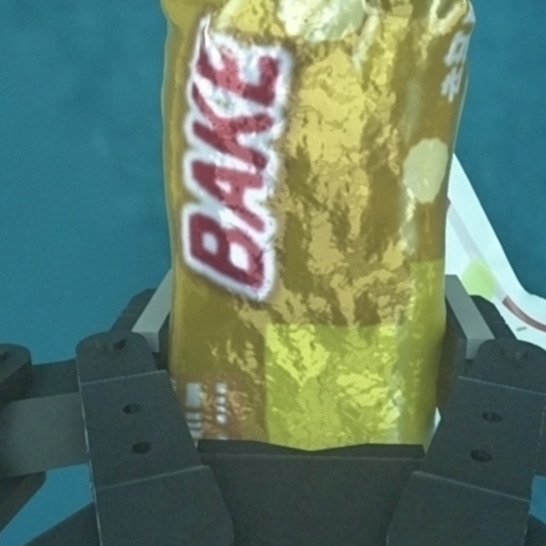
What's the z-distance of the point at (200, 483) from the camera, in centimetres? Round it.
7 cm
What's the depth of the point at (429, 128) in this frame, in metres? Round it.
0.11 m
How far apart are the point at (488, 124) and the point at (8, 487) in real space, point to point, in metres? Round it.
0.22 m
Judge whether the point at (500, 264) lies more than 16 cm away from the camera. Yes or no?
yes
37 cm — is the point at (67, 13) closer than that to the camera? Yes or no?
yes
